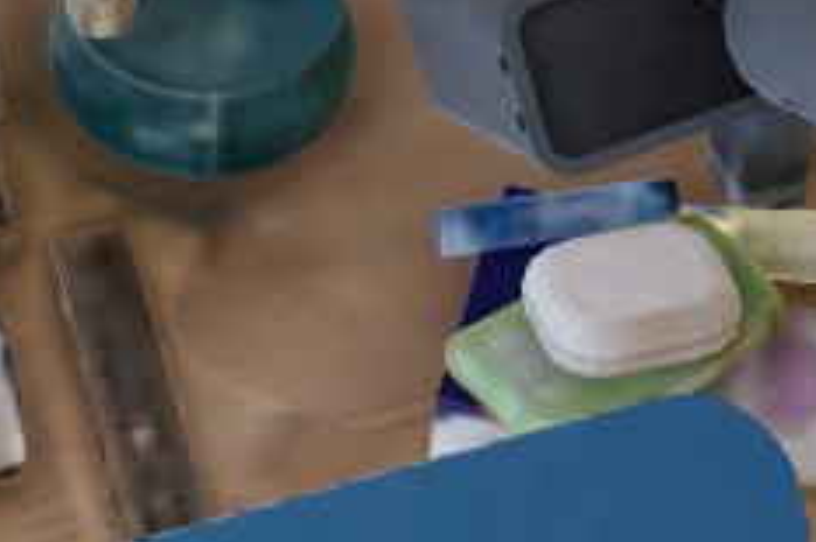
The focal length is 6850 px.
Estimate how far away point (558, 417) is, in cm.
187.7
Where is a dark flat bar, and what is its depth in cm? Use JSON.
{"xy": [85, 281], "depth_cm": 196.0}
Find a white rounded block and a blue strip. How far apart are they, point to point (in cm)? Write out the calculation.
White rounded block: at (579, 291), depth ~ 188.6 cm
Blue strip: at (506, 215), depth ~ 193.5 cm
Gap in the image plane ~ 2.6 cm
Depth gap = 193.5 - 188.6 = 4.9 cm
Straight-line distance = sqrt(gap in the image plane**2 + depth gap**2) = sqrt(2.6**2 + 4.9**2) = 5.5 cm
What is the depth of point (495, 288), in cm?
192.8
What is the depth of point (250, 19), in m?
1.990
